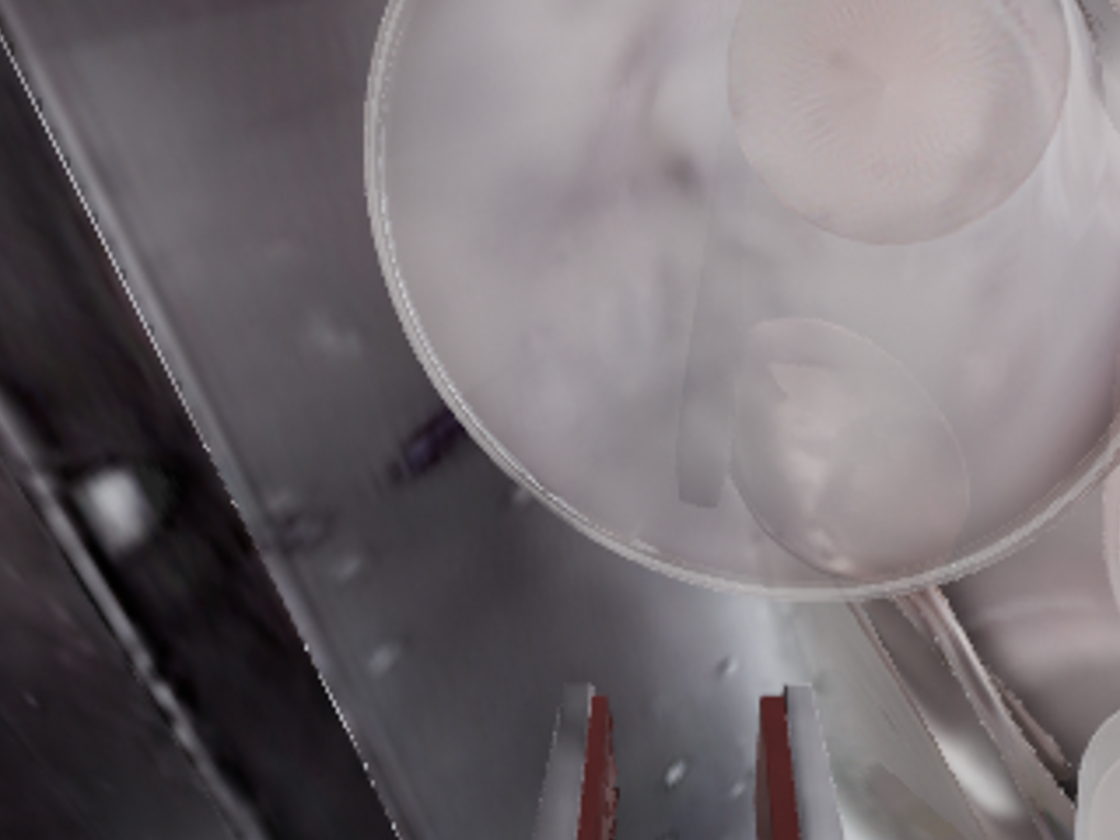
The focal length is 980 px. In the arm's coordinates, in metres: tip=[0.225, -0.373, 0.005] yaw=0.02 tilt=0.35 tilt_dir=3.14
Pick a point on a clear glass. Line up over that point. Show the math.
Clear glass: pixel (701, 250)
Spot straight below the gripper: (825, 444)
Gap right in the picture ≈ -0.011 m
Gap up in the picture ≈ 0.054 m
Picture right, in the arm's axes = (cos(yaw), sin(yaw)) = (cos(0.02), sin(0.02)) = (1.000, 0.020)
Picture up, in the arm's axes = (-sin(yaw), cos(yaw)) = (-0.020, 1.000)
Move = gap right * picture right + gap up * picture up = -0.011 * (1.000, 0.020) + 0.054 * (-0.020, 1.000) = (-0.012, 0.054) m
Goal = tip + move = (0.225, -0.373) + (-0.012, 0.054) = (0.213, -0.319) m
Distance to move = sqrt((-0.012)^2 + 0.054^2) = 0.055 m
Lined up before the move (within 0.02 m)? 0.055 >= 0.02, so no
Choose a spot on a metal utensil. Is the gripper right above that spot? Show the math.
Metal utensil: pixel (1034, 792)
Spot straight below the gripper: (825, 444)
Gap right in the picture ≈ 0.054 m
Gap up in the picture ≈ -0.080 m
Picture right, in the arm's axes = (cos(yaw), sin(yaw)) = (cos(0.02), sin(0.02)) = (1.000, 0.020)
Picture up, in the arm's axes = (-sin(yaw), cos(yaw)) = (-0.020, 1.000)
Move = gap right * picture right + gap up * picture up = 0.054 * (1.000, 0.020) + (-0.080) * (-0.020, 1.000) = (0.056, -0.079) m
Goal = tip + move = (0.225, -0.373) + (0.056, -0.079) = (0.281, -0.452) m
Distance to move = sqrt(0.056^2 + (-0.079)^2) = 0.097 m
Lined up (within 0.02 m)? 0.097 >= 0.02, so no
